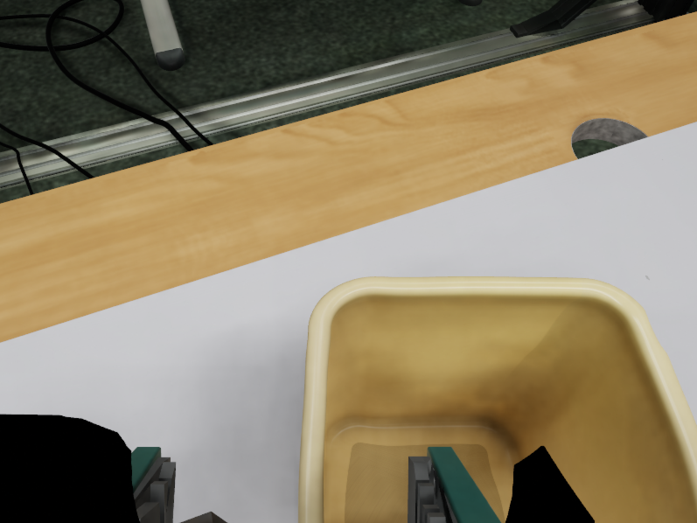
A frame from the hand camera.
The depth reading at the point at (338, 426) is 8.6 in.
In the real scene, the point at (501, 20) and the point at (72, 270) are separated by 53.1 in, point to point.
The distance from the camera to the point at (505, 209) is 11.4 in.
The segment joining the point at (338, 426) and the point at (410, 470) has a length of 5.2 in.
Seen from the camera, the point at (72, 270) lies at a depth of 11.1 in.
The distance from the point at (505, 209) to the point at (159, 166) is 7.5 in.
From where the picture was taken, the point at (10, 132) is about 43.3 in away.
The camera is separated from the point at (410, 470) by 3.6 in.
